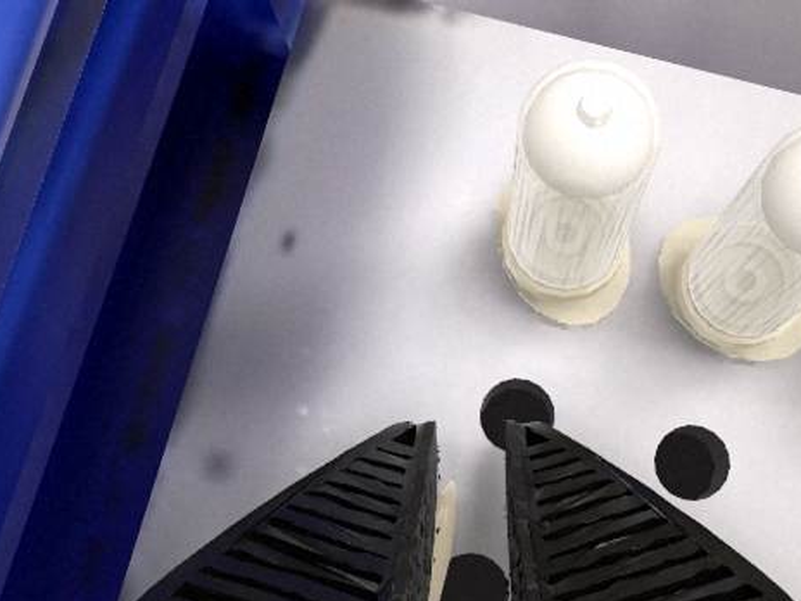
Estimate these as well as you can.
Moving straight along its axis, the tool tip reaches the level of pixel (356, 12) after 2 inches.
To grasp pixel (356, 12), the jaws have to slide left.
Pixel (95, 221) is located 2 inches from the end effector's fingertips.
